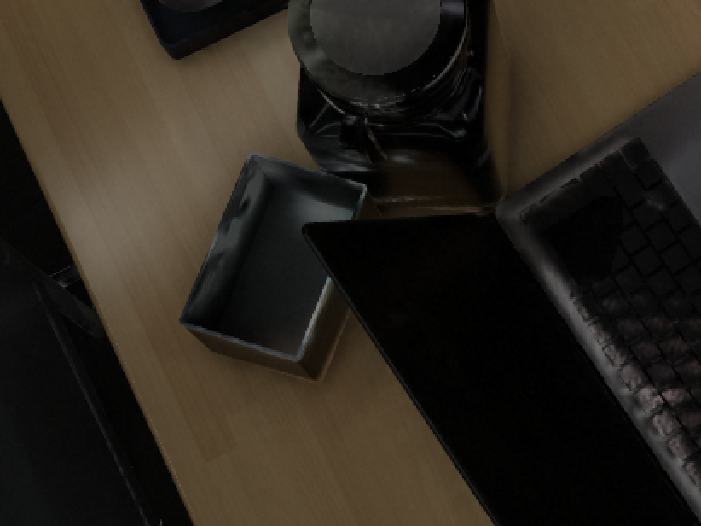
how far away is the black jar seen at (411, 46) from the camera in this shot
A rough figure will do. 99 centimetres.
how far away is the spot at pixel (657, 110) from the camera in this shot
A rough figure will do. 113 centimetres.
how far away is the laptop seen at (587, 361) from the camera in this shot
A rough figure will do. 109 centimetres.
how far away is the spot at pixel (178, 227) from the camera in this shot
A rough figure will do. 119 centimetres.
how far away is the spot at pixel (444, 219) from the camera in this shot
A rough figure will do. 109 centimetres.
